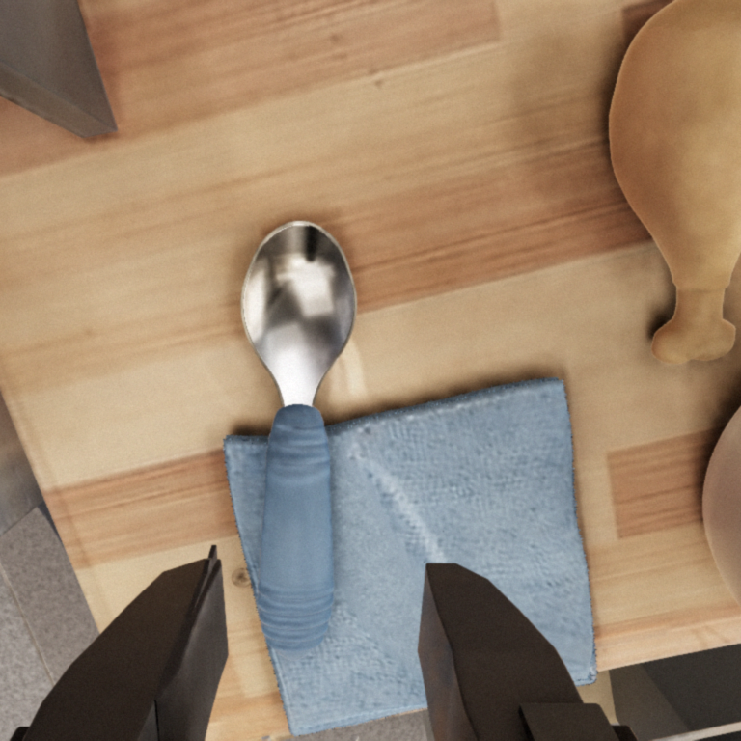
### How should I move — left/right, up/down — so the gripper aims at the spoon at (315, 281)? Round it.
0 centimeters to the left; 6 centimeters up

### How should I move — left/right, up/down — so the gripper aims at the point at (675, 297)? Round it.
10 centimeters to the right; 5 centimeters up

### How should I move — left/right, up/down — so the gripper aims at the point at (713, 8)? Round it.
8 centimeters to the right; 12 centimeters up

### gap between jaw tips and the point at (84, 532)? Round it.
around 10 centimeters

### Would moving the gripper 3 centimeters in its pointing direction leave it still before the spoon at (315, 281)? Yes or no?
yes

